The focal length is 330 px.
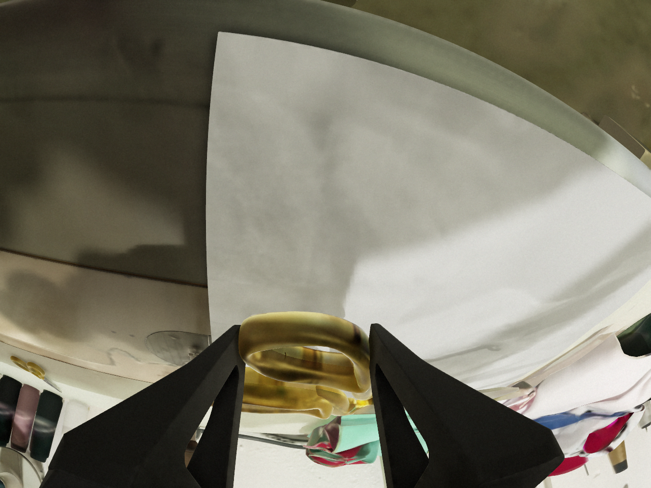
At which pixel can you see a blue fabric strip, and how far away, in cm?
(567, 420), 32.0 cm

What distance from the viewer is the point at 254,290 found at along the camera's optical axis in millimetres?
145

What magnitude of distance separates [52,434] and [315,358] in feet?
1.706

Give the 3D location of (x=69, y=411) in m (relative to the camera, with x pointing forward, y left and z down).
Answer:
(0.344, 0.392, 0.256)

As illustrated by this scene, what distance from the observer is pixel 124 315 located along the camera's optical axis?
0.165m

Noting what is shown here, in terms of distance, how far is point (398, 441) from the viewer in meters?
0.086

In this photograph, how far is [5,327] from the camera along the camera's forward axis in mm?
187

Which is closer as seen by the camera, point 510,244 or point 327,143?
point 327,143

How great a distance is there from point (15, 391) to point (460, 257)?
64.1 centimetres

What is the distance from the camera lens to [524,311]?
184mm

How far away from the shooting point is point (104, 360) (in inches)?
8.74

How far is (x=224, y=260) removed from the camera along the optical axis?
0.129m

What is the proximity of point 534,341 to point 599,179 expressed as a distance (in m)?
0.176

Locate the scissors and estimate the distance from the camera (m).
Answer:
[274,335], 0.097 m

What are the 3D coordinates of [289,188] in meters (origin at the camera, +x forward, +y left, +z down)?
(0.105, 0.012, -0.018)

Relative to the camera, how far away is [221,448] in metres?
0.083

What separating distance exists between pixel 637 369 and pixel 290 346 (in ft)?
1.368

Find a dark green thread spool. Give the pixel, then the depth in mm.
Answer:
[39, 437], 291 mm

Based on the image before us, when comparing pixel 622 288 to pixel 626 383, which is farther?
pixel 626 383

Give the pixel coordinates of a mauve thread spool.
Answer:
(21, 425)
